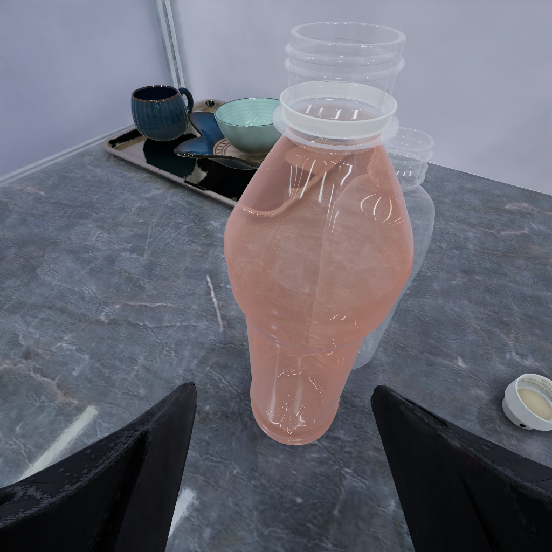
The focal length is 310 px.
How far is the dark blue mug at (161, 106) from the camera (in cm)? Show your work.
True span ≈ 9.3 cm
Endpoints: (161, 85), (161, 141)
Apparent span = 141 - 85 = 56 px
Depth = focal length * true span / apparent span = 310 * 9.3 / 56 = 51.5 cm
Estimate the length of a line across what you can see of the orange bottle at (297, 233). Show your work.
True span ≈ 5.9 cm
Endpoints: (223, 236), (412, 229)
Apparent span = sqrt((412 - 223)^2 + (236 - 229)^2) = 189 px
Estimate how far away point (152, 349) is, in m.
0.261
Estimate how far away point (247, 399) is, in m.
0.233
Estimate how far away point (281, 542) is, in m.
0.179
